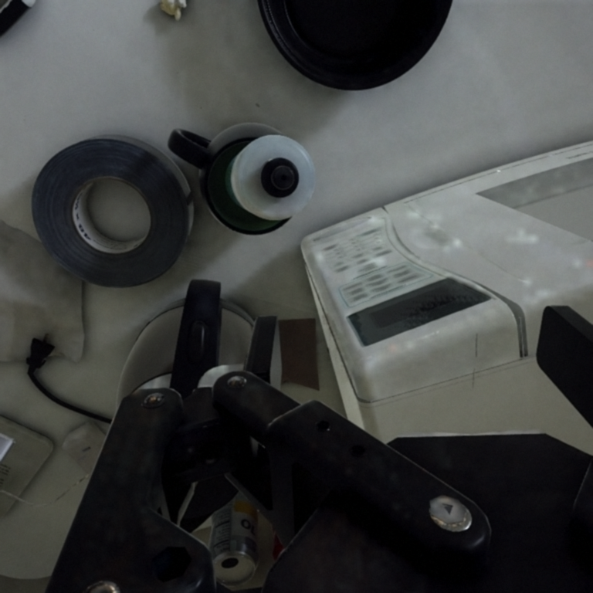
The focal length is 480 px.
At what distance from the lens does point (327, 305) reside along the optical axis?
0.377 meters

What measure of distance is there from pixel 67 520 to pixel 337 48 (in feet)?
2.333

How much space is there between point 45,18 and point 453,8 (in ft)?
1.321

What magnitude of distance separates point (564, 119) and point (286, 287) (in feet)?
1.221

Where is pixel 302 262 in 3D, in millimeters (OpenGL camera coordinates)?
(7, 41, -577)

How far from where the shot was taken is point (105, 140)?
0.460 metres

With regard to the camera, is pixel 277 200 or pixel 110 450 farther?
pixel 277 200

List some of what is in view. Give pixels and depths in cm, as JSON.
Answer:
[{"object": "black power cord", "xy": [38, 359], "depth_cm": 57.0}, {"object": "gray tape", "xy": [145, 253], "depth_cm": 50.5}]

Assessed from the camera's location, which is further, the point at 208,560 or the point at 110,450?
the point at 110,450

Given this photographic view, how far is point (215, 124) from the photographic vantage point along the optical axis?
1.670ft

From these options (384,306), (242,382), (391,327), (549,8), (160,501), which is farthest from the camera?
(549,8)

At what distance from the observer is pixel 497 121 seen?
53.8 cm

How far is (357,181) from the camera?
0.547 meters

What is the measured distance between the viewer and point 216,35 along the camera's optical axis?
0.478m

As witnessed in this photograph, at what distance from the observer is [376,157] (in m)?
0.539

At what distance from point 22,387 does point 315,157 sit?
0.458 meters

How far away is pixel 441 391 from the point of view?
0.290m

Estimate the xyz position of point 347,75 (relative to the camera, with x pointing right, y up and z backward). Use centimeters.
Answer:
(4.9, 21.6, -46.8)
